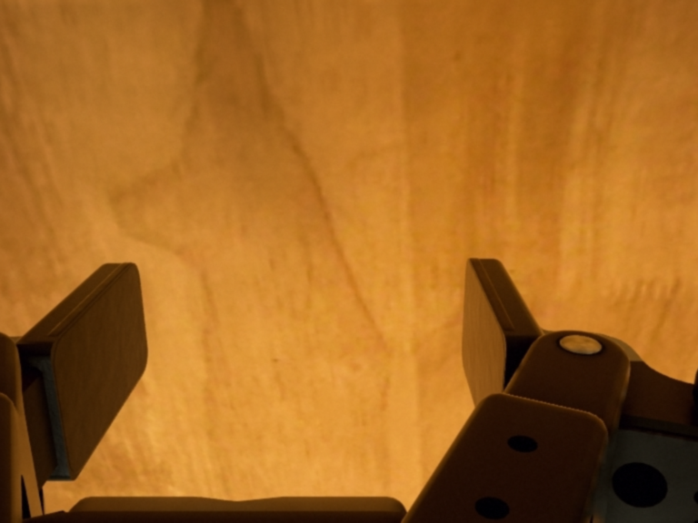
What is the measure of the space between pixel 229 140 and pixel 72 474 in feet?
0.265

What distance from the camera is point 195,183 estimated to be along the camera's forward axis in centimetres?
16.1

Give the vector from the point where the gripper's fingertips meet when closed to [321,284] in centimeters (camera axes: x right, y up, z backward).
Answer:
(0.1, 0.1, -3.9)

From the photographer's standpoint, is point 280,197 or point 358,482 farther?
point 358,482

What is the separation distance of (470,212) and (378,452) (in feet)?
0.277

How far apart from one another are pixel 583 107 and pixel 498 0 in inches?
1.17

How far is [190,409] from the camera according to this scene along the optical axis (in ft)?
0.655

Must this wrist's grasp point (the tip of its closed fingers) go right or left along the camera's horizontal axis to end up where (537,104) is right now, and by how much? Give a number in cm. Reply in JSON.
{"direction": "right", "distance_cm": 4.9}

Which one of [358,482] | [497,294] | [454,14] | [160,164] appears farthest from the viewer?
[358,482]

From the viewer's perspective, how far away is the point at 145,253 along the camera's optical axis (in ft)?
0.563

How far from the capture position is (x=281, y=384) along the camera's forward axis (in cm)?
19.3

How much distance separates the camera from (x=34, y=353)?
9.3cm

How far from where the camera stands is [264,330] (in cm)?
18.3

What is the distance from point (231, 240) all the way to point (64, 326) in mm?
73

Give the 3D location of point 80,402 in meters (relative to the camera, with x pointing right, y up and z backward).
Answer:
(-0.040, -0.021, -0.102)

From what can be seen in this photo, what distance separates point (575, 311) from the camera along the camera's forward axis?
175 millimetres

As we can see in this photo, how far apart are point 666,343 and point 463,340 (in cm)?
7.9

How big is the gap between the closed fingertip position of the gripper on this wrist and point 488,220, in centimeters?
5.2

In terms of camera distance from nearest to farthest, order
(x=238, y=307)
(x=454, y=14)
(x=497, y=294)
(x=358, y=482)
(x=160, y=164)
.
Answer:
(x=497, y=294) → (x=454, y=14) → (x=160, y=164) → (x=238, y=307) → (x=358, y=482)

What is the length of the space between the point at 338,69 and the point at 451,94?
0.025 m

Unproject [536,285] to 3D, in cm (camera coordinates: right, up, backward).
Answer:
(4.7, -0.6, -17.1)

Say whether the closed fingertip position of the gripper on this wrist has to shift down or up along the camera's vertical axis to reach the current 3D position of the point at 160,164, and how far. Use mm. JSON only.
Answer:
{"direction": "up", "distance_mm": 29}

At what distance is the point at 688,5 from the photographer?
0.441 ft

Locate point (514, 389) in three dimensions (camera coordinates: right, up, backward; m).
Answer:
(0.018, -0.014, -0.073)

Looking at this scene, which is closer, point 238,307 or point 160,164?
point 160,164

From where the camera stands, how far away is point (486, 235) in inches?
6.47

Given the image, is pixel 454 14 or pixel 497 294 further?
pixel 454 14
